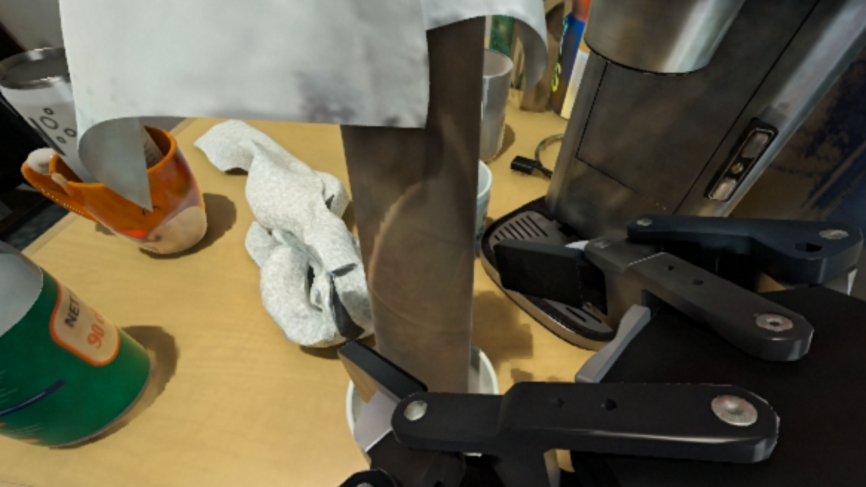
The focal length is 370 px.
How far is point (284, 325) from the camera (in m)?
0.28
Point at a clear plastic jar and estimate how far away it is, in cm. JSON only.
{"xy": [36, 352], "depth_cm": 19.6}
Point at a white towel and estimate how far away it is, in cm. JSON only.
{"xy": [303, 299], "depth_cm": 29.3}
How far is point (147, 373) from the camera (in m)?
0.27
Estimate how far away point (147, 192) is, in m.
0.11
